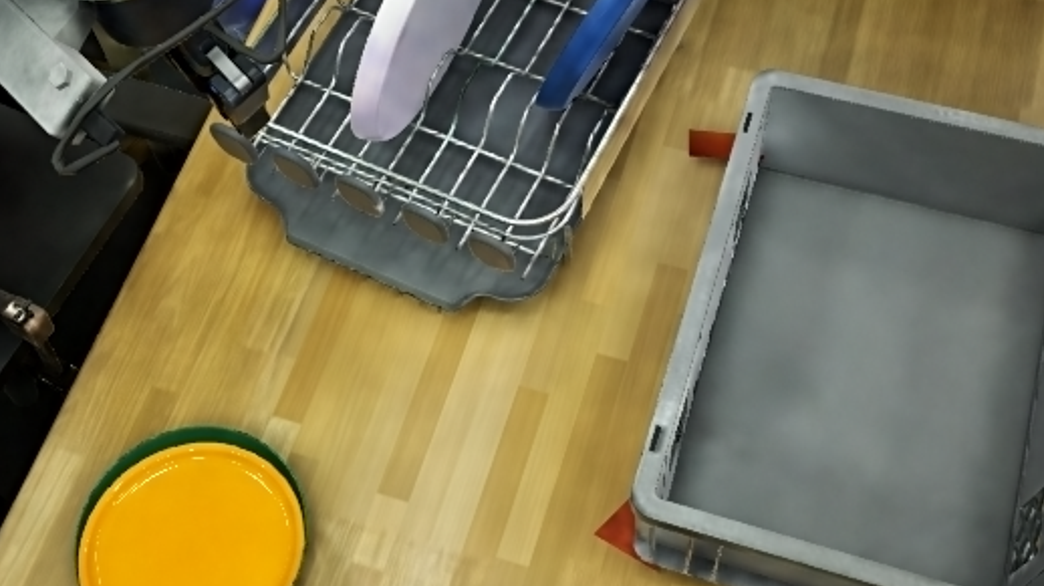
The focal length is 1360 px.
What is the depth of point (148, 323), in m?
1.18
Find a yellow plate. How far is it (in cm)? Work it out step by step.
Position in the image: (232, 550)
Edge pixels: (79, 549), (304, 549)
Span in pixels = 304 - 79 = 225 px
True span ≈ 17.8 cm
Depth = focal length × true span / span in pixels = 1360 × 17.8 / 225 = 107.6 cm
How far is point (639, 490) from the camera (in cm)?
95.2
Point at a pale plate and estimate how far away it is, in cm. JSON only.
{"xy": [379, 109], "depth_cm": 106.8}
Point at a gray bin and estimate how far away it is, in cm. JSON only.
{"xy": [889, 504], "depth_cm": 105.2}
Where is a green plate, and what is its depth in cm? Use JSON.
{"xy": [123, 464], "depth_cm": 110.4}
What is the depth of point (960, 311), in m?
1.13
